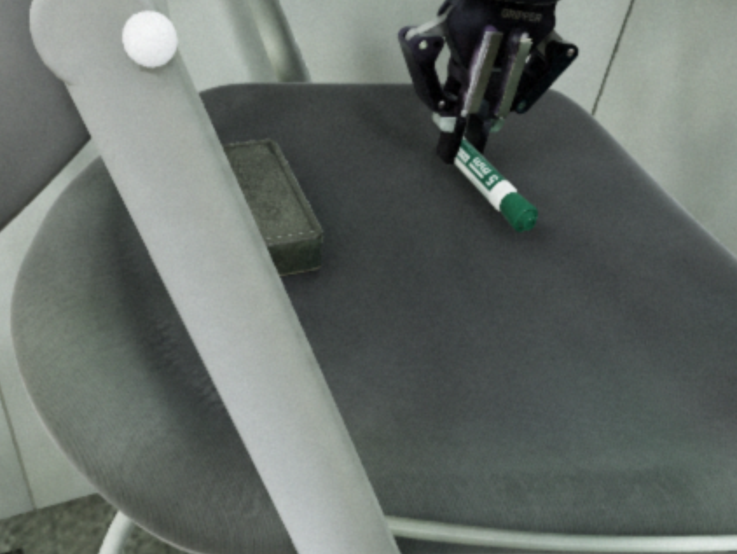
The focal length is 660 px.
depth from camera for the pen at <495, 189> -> Close to 45.8 centimetres.
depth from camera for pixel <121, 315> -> Close to 36.4 centimetres.
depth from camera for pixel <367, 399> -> Close to 33.1 centimetres.
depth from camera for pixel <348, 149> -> Close to 54.2 centimetres.
